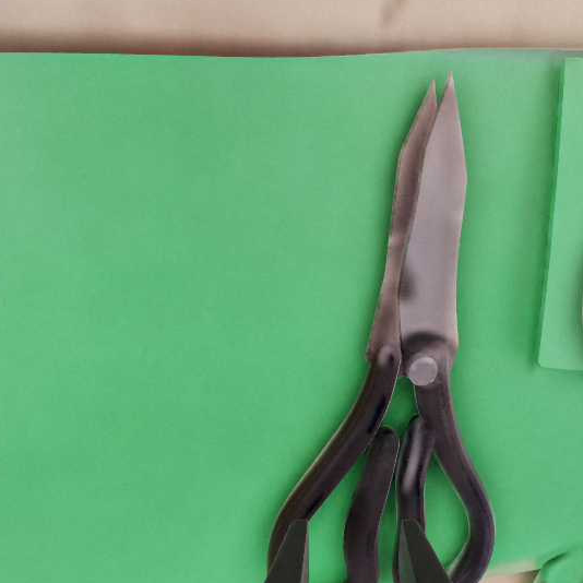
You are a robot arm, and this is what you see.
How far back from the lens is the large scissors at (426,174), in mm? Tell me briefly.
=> It's 126mm away.
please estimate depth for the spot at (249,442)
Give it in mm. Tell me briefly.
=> Its depth is about 157mm.
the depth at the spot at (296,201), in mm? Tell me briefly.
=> Roughly 132mm from the viewpoint.
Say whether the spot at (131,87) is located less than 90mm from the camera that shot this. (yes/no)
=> No
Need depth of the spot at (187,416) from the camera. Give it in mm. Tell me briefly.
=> That's 151mm.
